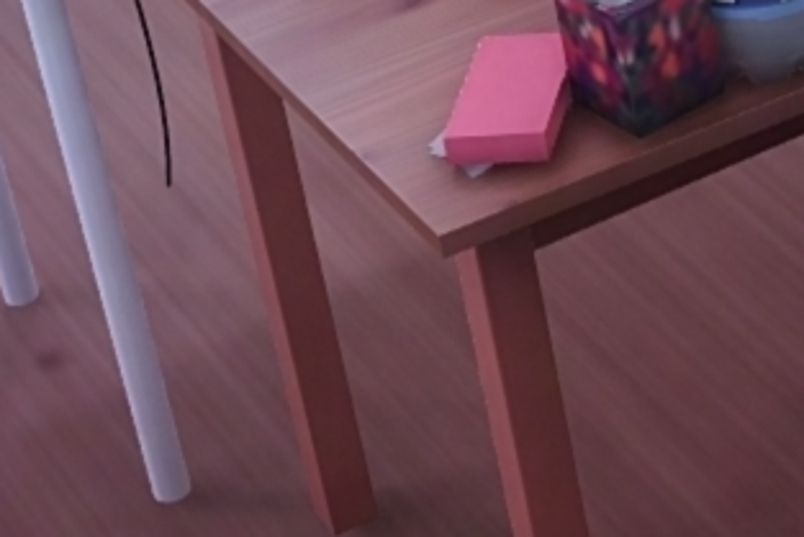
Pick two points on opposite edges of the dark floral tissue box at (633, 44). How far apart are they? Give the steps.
Real size: about 12.8 cm
Endpoints: (565, 57), (713, 29)
Size in the image = sqrt((713 - 565)^2 + (57 - 29)^2) = 151 px
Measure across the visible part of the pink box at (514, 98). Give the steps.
Real size: about 9.4 cm
Endpoints: (457, 98), (570, 98)
Size in the image = 570 - 457 = 113 px
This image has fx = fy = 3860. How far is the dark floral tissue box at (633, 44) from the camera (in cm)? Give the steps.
Depth = focal length * real size / size in the image = 3860 * 12.8 / 151 = 327.2 cm
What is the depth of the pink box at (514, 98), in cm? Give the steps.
Depth = focal length * real size / size in the image = 3860 * 9.4 / 113 = 321.1 cm
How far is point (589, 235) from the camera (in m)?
4.408
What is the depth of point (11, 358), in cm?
438.3
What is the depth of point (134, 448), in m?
4.197
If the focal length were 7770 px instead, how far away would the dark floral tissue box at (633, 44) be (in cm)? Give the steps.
Depth = focal length * real size / size in the image = 7770 * 12.8 / 151 = 658.6 cm
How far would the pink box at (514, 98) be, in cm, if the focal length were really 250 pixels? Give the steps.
Depth = focal length * real size / size in the image = 250 * 9.4 / 113 = 20.8 cm
